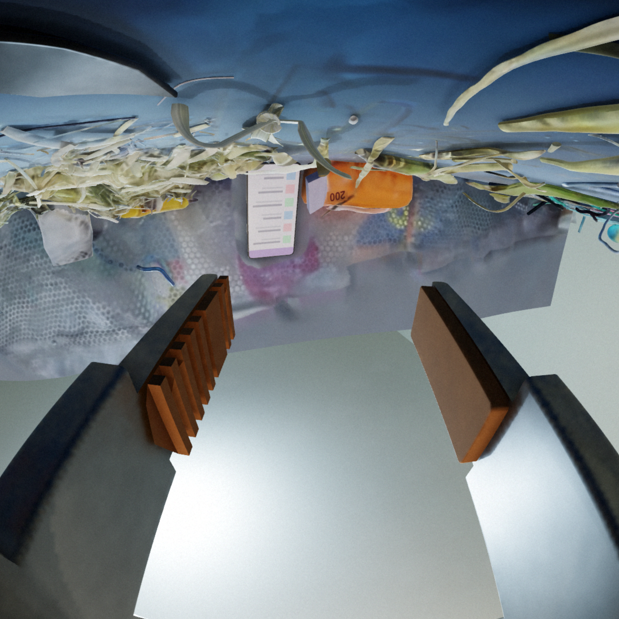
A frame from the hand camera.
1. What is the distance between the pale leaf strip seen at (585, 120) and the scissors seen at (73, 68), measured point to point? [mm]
About 171 mm
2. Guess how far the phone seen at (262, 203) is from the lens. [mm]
About 438 mm
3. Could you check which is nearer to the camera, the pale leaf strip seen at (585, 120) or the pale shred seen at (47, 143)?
The pale leaf strip
